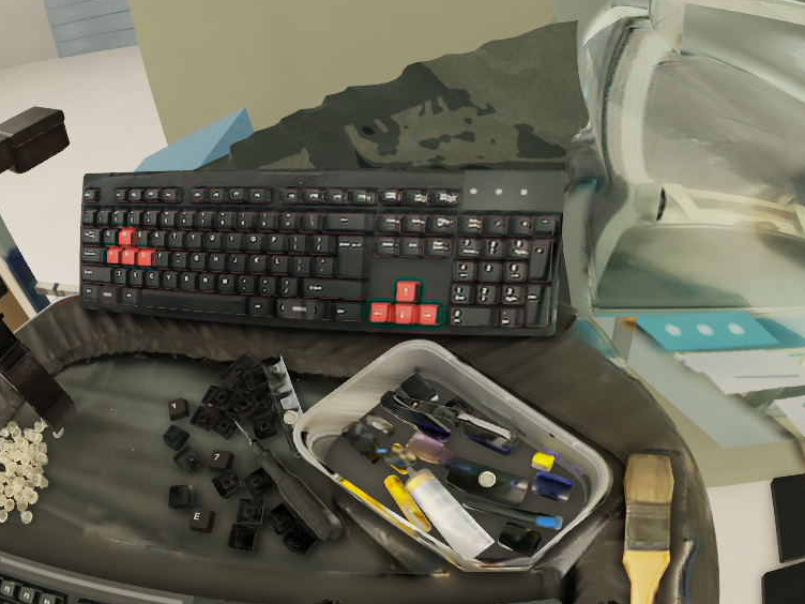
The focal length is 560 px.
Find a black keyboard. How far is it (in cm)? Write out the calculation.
Position in the image: (470, 240)
Endpoints: (319, 328), (323, 168)
Span in the image = √((323 - 319)² + (328 - 168)²) = 160 px
Physical span ≈ 12.8 cm
Depth = focal length · physical span / span in the image = 560 · 12.8 / 160 = 44.8 cm
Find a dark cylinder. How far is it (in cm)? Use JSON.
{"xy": [516, 486], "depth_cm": 32.0}
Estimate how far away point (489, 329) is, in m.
0.425
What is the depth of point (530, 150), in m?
0.553
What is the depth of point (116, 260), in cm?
42.9
